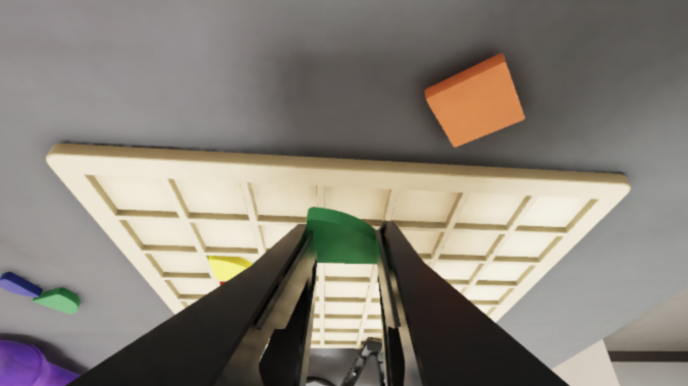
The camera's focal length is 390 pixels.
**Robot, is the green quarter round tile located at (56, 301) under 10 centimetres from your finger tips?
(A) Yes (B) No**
B

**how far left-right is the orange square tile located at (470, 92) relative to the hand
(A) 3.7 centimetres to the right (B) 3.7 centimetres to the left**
A

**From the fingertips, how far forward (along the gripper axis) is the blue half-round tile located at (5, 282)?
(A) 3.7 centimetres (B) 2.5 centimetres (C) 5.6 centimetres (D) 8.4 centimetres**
C

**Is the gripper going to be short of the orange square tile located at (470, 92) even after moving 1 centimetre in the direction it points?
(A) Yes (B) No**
A

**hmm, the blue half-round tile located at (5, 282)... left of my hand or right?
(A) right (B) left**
B

